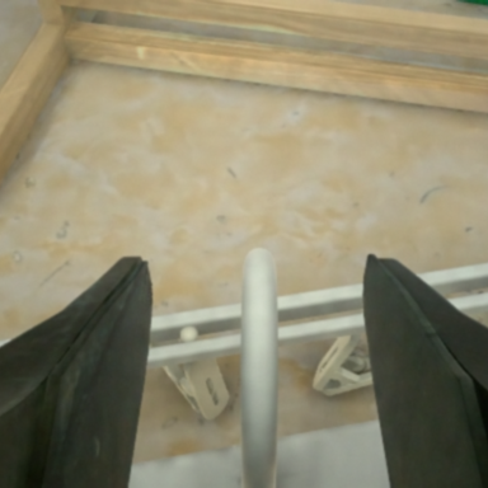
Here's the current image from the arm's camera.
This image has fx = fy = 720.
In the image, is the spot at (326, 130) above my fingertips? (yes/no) Yes.
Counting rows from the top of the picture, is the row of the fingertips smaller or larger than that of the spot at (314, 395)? The row number is smaller for the fingertips.
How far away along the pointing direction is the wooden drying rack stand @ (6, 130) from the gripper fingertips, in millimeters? 180mm in the pointing direction.
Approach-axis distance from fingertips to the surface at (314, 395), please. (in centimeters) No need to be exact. 4cm from the fingertips.
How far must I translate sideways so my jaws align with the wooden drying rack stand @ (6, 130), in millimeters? For the wooden drying rack stand @ (6, 130): 129mm to the left.
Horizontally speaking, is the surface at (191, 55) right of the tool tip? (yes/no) No.
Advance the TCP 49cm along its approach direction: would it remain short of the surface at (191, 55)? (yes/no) No.
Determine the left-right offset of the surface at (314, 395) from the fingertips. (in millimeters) Something like 25mm to the right.
